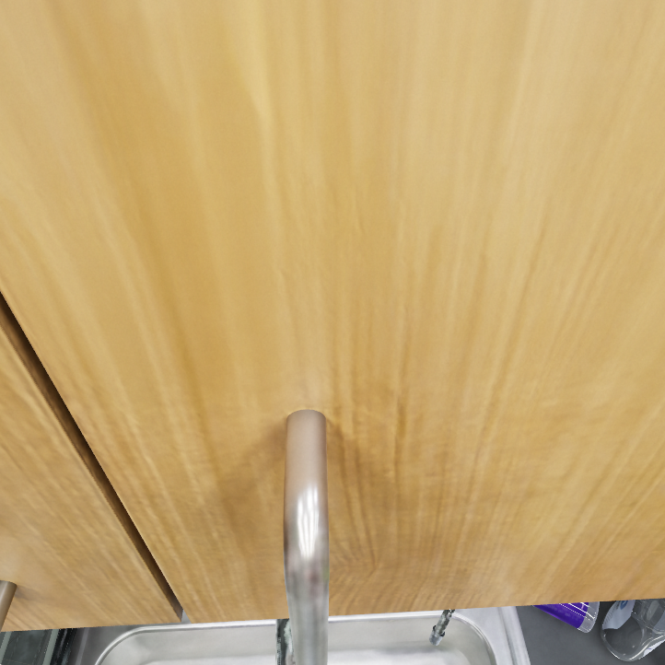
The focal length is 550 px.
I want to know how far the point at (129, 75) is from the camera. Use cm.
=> 7.0 cm
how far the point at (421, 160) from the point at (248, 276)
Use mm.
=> 37 mm
